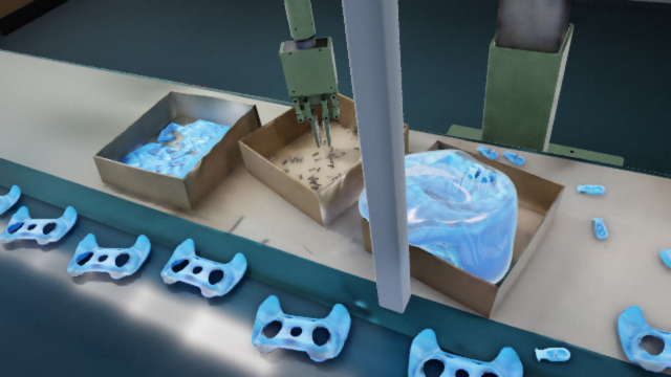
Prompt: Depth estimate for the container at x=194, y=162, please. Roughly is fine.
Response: around 107 cm

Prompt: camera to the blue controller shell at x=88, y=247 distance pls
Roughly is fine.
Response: around 94 cm

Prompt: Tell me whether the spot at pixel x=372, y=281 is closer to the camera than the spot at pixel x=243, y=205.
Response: yep

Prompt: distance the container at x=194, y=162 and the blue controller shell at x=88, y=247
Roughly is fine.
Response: around 27 cm

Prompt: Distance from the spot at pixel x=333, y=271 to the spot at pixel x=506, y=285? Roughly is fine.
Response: around 28 cm

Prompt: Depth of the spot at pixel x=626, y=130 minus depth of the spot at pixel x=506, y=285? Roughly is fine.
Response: around 135 cm

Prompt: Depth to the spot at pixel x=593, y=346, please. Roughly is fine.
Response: around 69 cm

